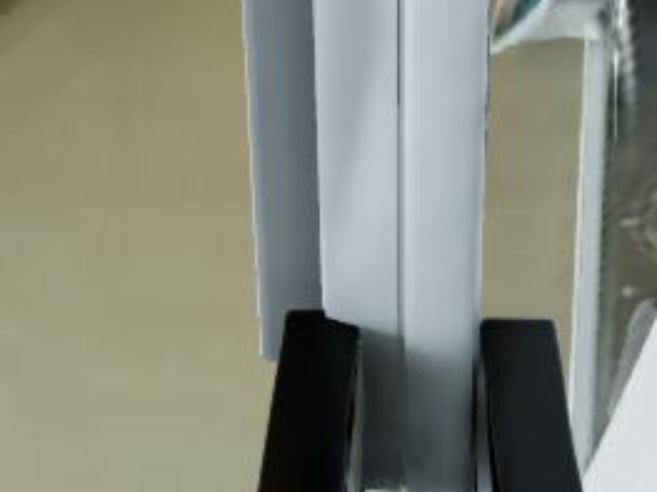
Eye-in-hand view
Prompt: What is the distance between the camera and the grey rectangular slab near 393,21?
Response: 12.2 cm.

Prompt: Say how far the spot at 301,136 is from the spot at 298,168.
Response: 0.3 cm.

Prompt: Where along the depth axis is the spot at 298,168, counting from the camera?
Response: 14.5 cm.

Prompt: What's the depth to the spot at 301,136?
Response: 14.4 cm.

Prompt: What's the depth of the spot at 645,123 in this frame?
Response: 116.2 cm.

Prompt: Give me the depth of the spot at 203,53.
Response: 135.9 cm.

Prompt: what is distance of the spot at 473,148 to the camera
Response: 12.3 cm.

